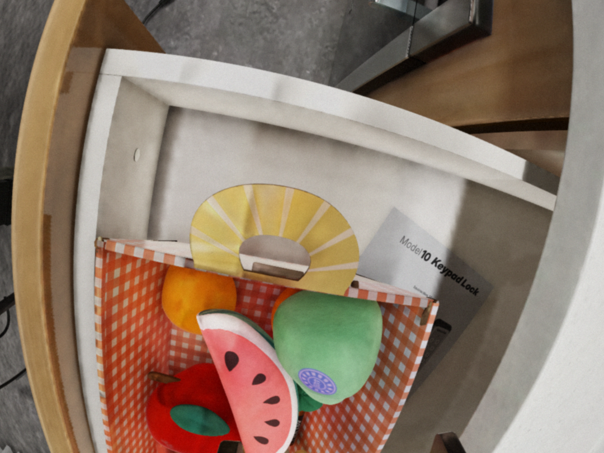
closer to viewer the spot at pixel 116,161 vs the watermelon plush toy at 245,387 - The spot at pixel 116,161.
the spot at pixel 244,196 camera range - 133 millimeters.
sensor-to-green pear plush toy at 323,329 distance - 164 millimeters.
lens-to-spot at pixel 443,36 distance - 254 millimeters.
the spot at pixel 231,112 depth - 207 millimeters.
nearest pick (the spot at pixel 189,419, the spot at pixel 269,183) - The spot at pixel 189,419.
